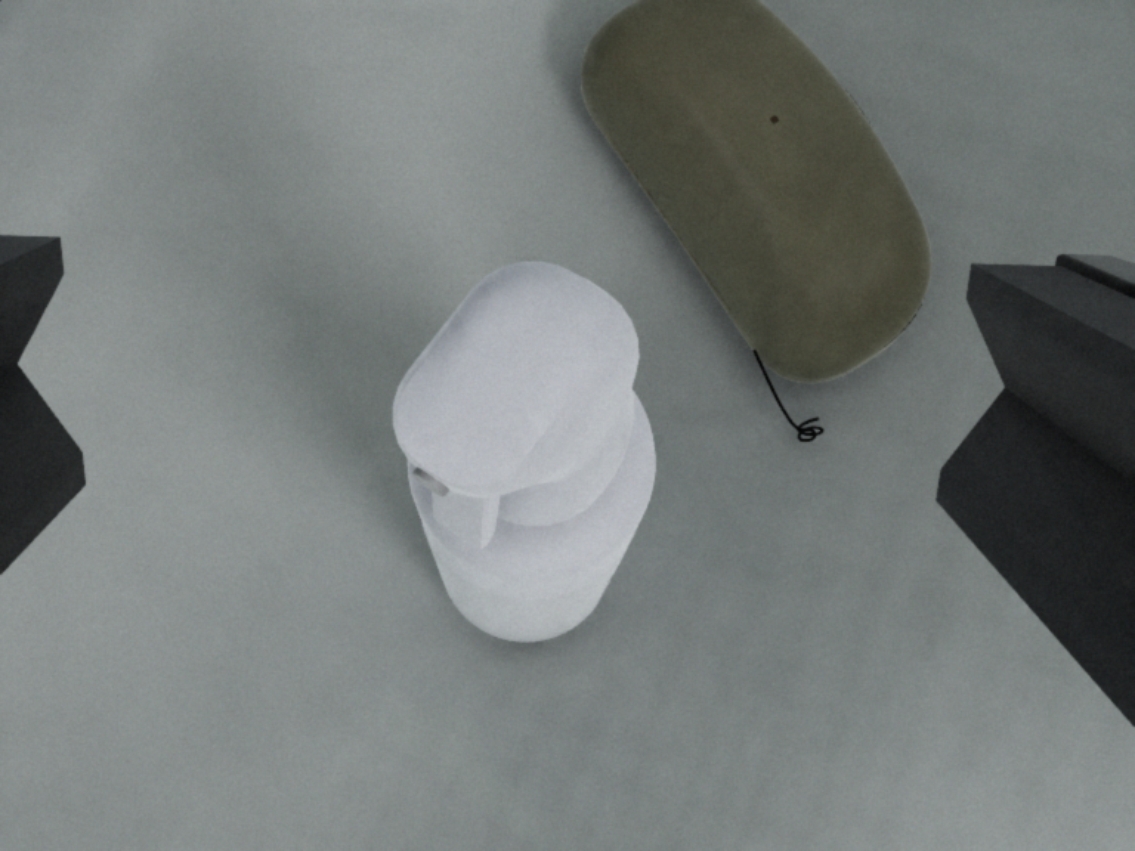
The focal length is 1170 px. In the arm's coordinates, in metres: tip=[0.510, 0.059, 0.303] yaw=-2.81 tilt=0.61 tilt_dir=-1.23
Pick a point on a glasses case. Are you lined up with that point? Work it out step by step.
Glasses case: pixel (832, 300)
Going straight down, the gripper lands at: (515, 657)
Gap right in the image ≈ 0.107 m
Gap up in the image ≈ 0.118 m
Image right, in the arm's axes = (cos(yaw), sin(yaw)) = (cos(-2.81), sin(-2.81)) = (-0.946, -0.326)
Image up, in the arm's axes = (-sin(yaw), cos(yaw)) = (0.326, -0.946)
Move = gap right × image right + gap up × image up = 0.107 × (-0.946, -0.326) + 0.118 × (0.326, -0.946) = (-0.063, -0.147) m
New position = tip + move = (0.510, 0.059) + (-0.063, -0.147) = (0.447, -0.088) m
Distance to move = √((-0.063)² + (-0.147)²) = 0.160 m
Lined up (within 0.02 m)? 0.160 ≥ 0.02, so no
